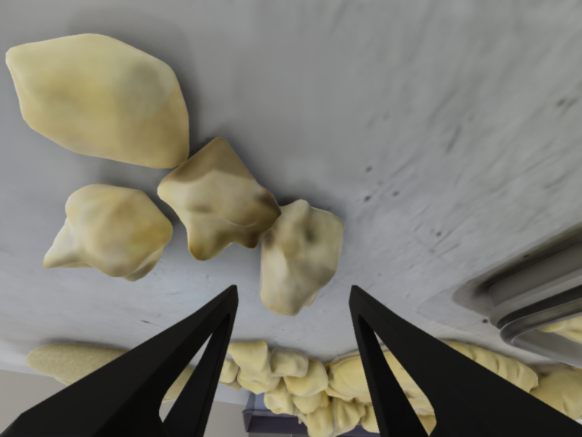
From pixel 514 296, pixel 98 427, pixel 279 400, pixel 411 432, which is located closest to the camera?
pixel 98 427

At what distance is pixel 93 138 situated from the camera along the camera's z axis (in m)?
0.068

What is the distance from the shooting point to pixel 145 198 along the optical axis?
4.56 inches

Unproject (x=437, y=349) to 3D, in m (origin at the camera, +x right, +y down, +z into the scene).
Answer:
(0.043, 0.038, 0.054)

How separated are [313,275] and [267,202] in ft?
0.161

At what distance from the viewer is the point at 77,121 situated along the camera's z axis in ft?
0.212

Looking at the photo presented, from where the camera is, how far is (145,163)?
0.077 m

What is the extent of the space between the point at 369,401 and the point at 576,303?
1.077 ft

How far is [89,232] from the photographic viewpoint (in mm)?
93

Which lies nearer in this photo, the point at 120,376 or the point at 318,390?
the point at 120,376

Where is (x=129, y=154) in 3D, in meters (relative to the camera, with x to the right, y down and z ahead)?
(-0.064, -0.025, 0.072)

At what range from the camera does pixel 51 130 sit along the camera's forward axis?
0.066 metres

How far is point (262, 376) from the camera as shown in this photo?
0.245 metres

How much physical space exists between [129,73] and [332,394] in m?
0.440

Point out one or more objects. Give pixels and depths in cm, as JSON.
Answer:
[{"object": "dough chunk", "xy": [246, 353], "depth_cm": 25.2}]

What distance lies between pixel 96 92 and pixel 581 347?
1.449 feet

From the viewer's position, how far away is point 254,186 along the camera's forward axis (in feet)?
0.340
